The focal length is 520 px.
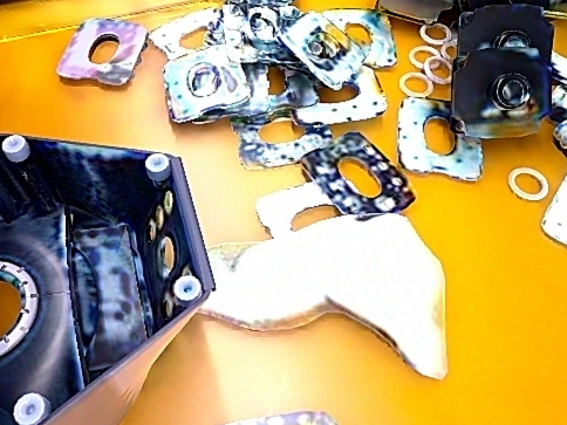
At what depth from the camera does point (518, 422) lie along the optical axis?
215mm

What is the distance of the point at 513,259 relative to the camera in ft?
0.82

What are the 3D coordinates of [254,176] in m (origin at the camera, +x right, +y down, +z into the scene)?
(-0.015, -0.018, 0.261)

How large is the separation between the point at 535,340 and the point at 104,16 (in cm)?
28.7

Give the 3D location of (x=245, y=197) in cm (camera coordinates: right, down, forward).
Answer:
(-1.9, -0.8, 25.5)

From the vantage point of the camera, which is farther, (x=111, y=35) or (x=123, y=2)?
(x=123, y=2)

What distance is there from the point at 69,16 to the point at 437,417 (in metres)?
0.29

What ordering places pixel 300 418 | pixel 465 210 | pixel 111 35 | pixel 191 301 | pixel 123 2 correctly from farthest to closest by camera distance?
pixel 123 2, pixel 111 35, pixel 465 210, pixel 300 418, pixel 191 301

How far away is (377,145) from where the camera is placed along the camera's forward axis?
27.7 centimetres

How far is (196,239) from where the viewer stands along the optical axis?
0.17 meters

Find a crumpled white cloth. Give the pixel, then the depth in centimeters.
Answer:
(326, 265), 21.9 centimeters

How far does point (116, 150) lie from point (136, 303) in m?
0.06

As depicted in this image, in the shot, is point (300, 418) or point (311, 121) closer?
point (300, 418)

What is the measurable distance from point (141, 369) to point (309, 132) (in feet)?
0.50

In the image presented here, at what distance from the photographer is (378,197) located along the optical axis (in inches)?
10.07

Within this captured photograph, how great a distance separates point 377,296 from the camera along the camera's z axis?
8.63 inches

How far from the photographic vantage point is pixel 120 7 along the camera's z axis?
0.31 m

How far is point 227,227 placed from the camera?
24.6cm
